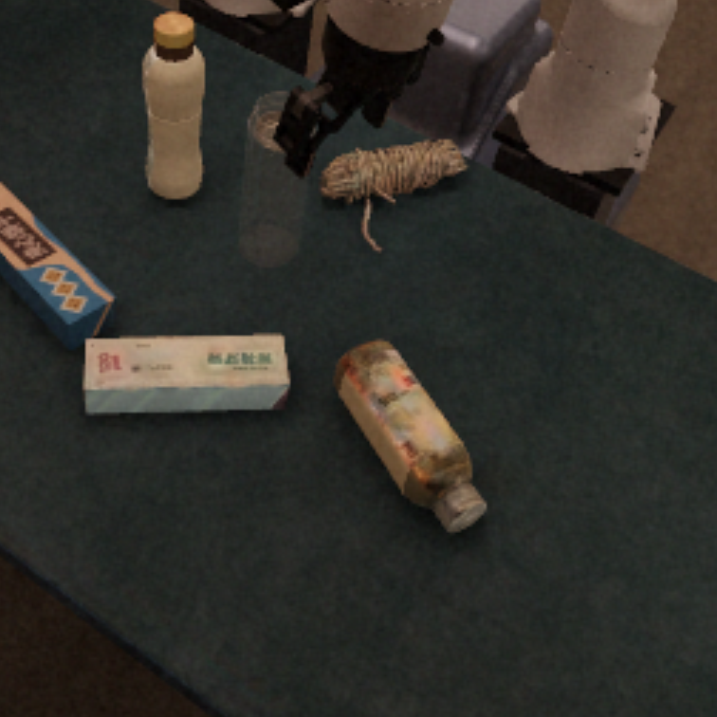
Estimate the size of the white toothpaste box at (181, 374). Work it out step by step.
True span: about 18.6 cm
Endpoints: (85, 374), (287, 374)
Span in pixels = 287 - 85 = 202 px
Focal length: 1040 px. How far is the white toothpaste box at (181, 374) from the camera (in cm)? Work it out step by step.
Distance = focal length * true span / span in pixels = 1040 * 18.6 / 202 = 95.8 cm
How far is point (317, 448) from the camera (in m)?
0.966
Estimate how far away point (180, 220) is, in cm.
115.6
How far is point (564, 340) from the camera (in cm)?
108.5
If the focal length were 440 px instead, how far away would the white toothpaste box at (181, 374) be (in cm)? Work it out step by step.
Distance = focal length * true span / span in pixels = 440 * 18.6 / 202 = 40.5 cm
